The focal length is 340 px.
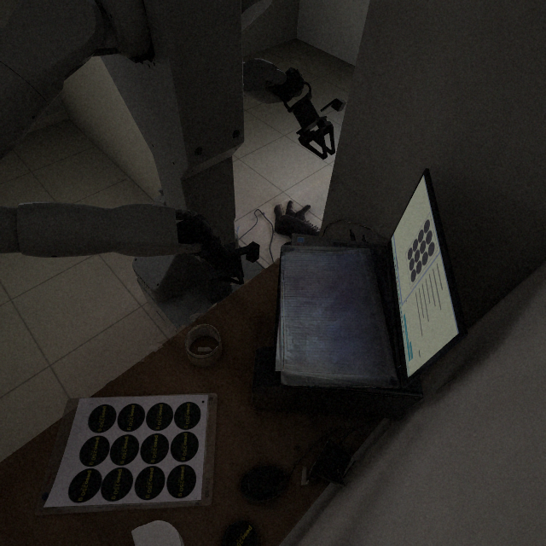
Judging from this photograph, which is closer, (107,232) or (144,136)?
(107,232)

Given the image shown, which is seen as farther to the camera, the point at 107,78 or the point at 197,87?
the point at 107,78

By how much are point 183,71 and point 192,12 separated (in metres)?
0.100

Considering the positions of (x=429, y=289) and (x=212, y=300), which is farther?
(x=212, y=300)

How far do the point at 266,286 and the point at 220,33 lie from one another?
2.040ft

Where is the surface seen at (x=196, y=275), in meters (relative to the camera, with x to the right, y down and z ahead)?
(-0.333, 0.009, 1.498)

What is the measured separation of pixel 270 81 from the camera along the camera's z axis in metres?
0.923

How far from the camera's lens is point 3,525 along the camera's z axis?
66.5cm

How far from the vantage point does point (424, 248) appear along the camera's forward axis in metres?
0.633

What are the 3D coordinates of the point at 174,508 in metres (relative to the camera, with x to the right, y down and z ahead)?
(-0.199, 0.477, 0.694)

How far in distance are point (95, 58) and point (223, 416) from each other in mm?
1830

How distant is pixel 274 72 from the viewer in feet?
3.000

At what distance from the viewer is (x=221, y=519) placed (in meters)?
0.687

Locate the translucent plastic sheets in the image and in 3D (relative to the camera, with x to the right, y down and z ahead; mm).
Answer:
(328, 287), at (125, 34, 780)

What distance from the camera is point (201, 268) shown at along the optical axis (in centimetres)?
138.4

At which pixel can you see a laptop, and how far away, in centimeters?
(414, 241), 68.8 centimeters

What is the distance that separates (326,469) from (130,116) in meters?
1.838

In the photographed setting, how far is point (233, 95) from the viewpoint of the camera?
0.822 meters

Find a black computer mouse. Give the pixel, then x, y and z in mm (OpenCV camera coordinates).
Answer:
(261, 489), at (-23, 437, 694)

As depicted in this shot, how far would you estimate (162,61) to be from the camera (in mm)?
691

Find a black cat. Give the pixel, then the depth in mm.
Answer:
[282, 224], 2066 mm
